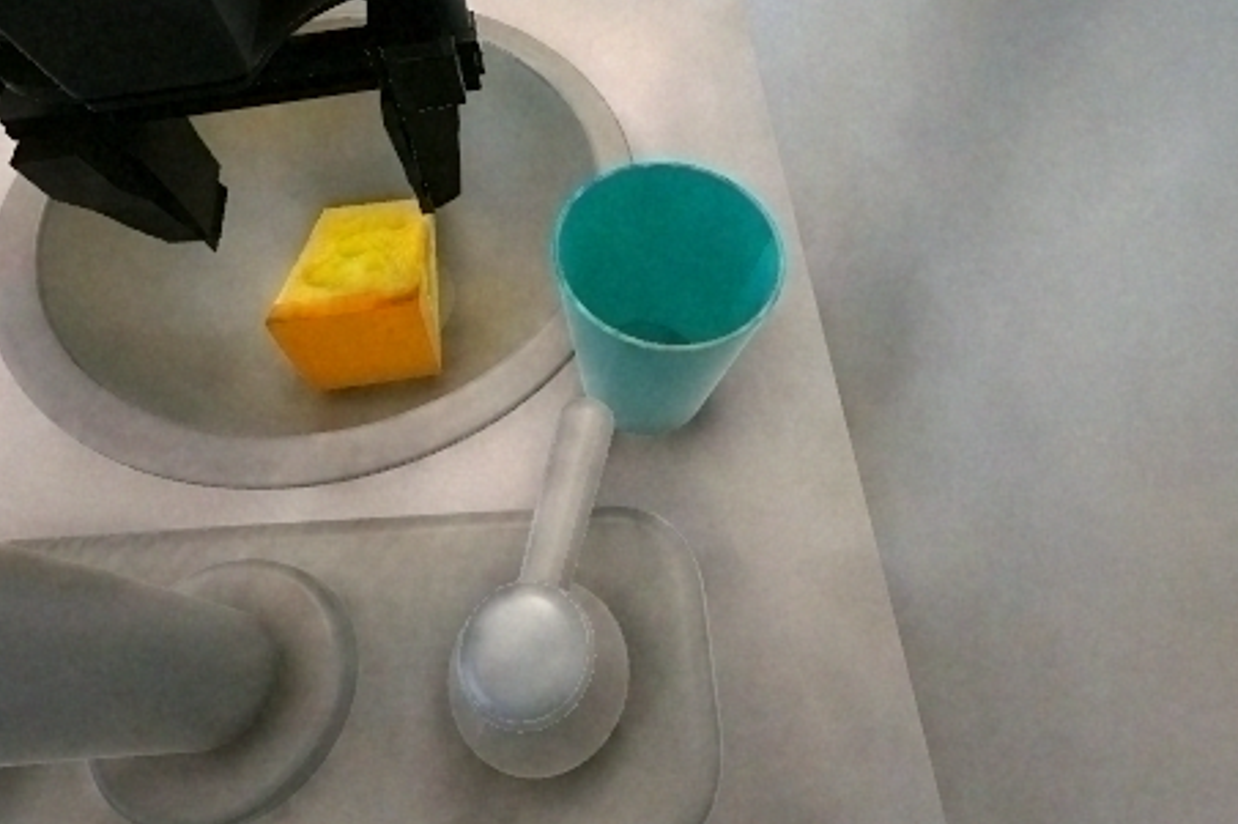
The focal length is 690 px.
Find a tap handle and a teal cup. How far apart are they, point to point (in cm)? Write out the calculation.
Tap handle: at (571, 655), depth ≈ 7.7 cm
Teal cup: at (669, 228), depth ≈ 14.1 cm
Offset across the image ≈ 5.8 cm
Depth offset = 14.1 − 7.7 = 6.4 cm
Total distance = √(offset across the image² + depth offset²) = √(5.8² + 6.4²) = 8.6 cm
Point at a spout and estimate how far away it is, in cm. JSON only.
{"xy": [124, 647], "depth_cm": 7.2}
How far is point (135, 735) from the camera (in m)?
0.079
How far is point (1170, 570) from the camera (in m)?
0.074
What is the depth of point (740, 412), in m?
0.159
